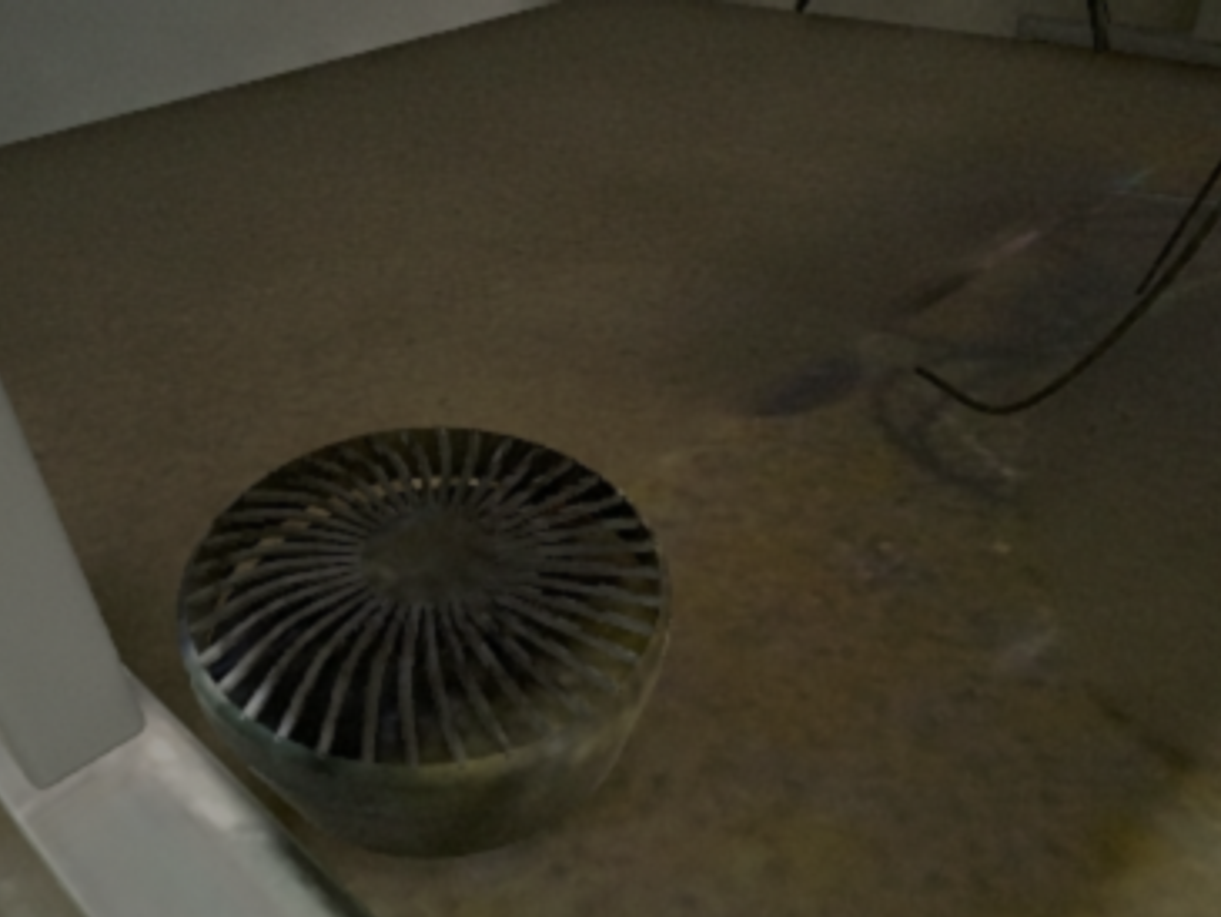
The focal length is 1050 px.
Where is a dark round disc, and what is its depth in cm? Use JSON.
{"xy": [456, 597], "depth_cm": 42.2}
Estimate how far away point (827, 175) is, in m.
1.03
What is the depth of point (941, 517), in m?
0.59
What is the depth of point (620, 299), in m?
0.84
